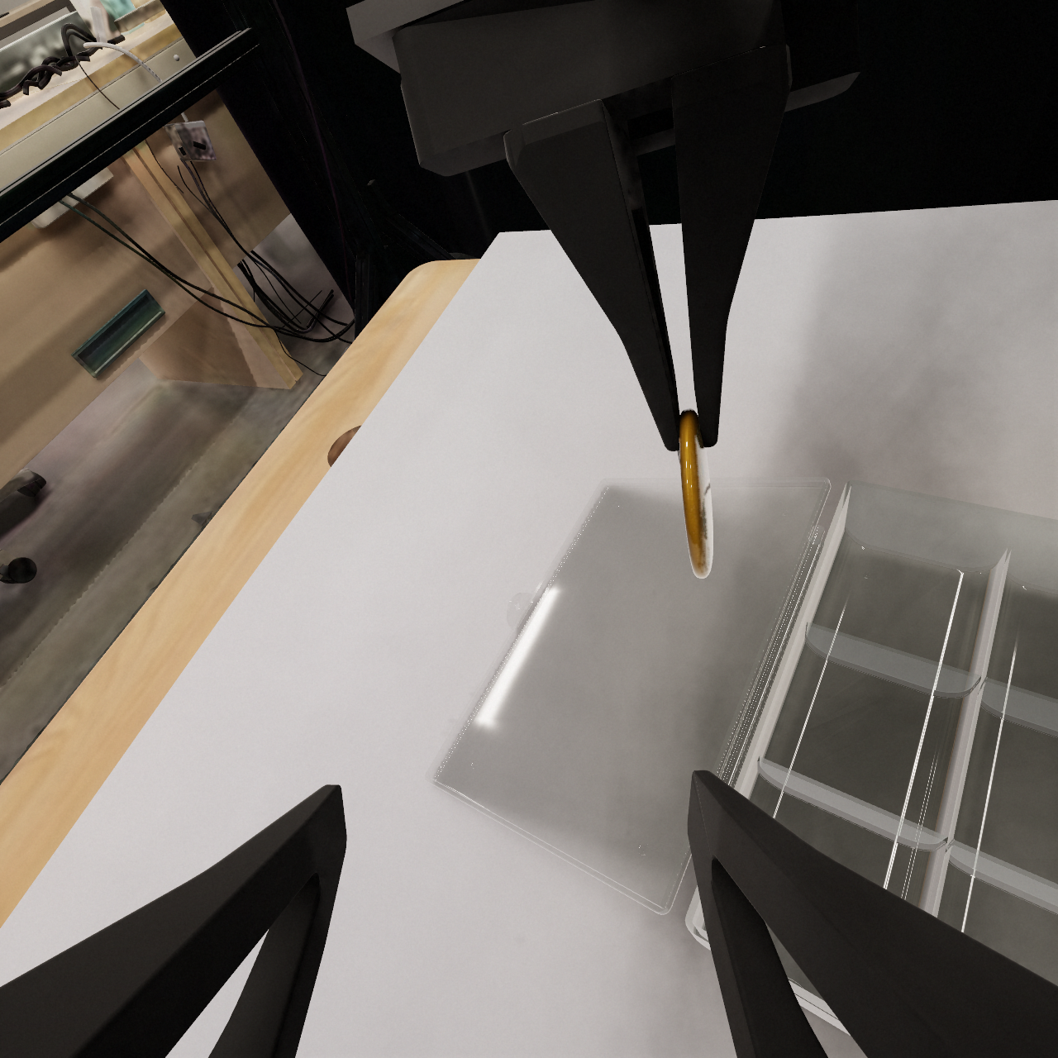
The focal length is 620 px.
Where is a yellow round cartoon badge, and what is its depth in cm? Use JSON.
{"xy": [688, 464], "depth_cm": 14.4}
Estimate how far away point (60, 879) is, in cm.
29.6
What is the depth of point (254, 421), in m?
1.650
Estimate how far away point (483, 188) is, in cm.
144.8
